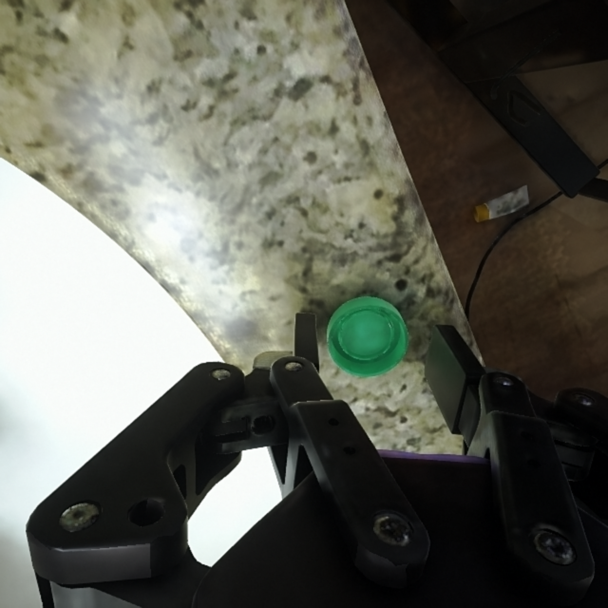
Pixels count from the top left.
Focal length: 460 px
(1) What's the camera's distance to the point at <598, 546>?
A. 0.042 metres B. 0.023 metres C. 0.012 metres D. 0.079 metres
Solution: D
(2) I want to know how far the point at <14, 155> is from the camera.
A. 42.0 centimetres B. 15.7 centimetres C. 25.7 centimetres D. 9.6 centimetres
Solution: B
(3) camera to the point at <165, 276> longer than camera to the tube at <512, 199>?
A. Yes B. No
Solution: B
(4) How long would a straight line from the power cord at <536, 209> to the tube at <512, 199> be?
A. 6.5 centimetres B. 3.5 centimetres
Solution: A
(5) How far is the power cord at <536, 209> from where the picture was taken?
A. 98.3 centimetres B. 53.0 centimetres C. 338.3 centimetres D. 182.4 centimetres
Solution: A
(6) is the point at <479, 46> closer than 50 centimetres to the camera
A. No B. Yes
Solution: A
